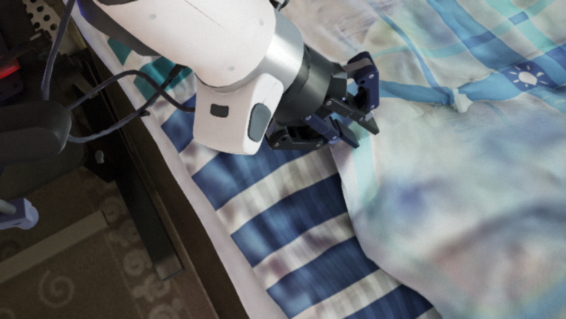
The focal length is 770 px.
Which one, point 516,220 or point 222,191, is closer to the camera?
point 516,220

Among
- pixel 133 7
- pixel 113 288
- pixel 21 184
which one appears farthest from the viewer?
pixel 113 288

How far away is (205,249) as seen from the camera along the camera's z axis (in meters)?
1.982

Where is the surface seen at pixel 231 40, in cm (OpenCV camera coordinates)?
(-4.0, -9.1, 58.9)

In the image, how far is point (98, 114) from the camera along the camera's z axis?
79.43 inches

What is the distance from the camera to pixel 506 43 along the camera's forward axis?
852mm

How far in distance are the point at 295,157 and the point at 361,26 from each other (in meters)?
0.168

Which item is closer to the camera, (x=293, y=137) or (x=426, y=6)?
(x=293, y=137)

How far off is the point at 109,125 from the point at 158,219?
0.291 m

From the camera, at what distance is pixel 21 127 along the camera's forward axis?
0.501m

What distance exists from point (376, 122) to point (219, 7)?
1.034 ft

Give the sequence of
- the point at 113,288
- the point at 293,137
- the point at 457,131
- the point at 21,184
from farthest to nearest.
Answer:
the point at 113,288
the point at 21,184
the point at 457,131
the point at 293,137

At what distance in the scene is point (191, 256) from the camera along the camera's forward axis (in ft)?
6.500

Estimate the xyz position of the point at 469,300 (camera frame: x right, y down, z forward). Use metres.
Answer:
(0.186, 0.141, 0.769)

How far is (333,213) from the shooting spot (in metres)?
0.842

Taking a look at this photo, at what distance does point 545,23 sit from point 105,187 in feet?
4.709

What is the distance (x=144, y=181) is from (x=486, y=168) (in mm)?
1366

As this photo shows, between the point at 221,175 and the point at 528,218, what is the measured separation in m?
0.324

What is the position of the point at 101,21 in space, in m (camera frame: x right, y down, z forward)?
(-0.147, -0.112, 0.621)

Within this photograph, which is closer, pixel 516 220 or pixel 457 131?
pixel 516 220

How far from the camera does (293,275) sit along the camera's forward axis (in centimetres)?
80.3

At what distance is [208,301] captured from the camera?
193.8 cm

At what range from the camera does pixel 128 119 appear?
772 mm
